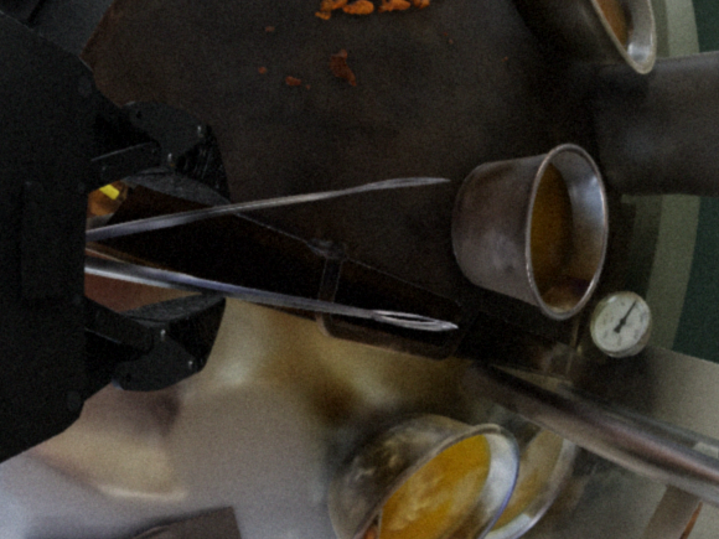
camera proximity the food scrap at <339, 70> vs the steel pot at <668, 149>	The food scrap
the small metal pot at <515, 231> range from camera	28.5 cm
depth reading for the spot at <481, 46>	34.7 cm
depth of the temperature gauge at <626, 335>	42.6 cm
distance the small metal pot at <515, 231> to the food scrap at <339, 70>	18.6 cm
depth reading for the spot at <70, 94>	5.7 cm
dist the steel pot at <668, 149> to the spot at <715, 371>	40.9 cm
